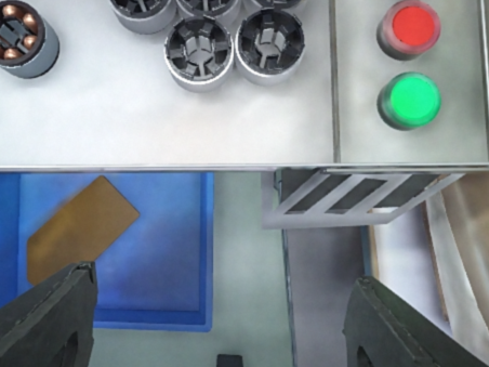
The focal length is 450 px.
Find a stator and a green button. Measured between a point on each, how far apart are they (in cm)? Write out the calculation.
Stator: at (23, 14), depth: about 24.1 cm
Green button: at (409, 93), depth: about 23.0 cm
Gap across the image: about 20.6 cm
Depth gap = 24.1 - 23.0 = 1.1 cm
Total distance = sqrt(gap across the image^2 + depth gap^2) = sqrt(20.6^2 + 1.1^2) = 20.6 cm
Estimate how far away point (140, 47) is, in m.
0.253
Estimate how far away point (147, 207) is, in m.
1.054
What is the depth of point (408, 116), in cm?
22.9
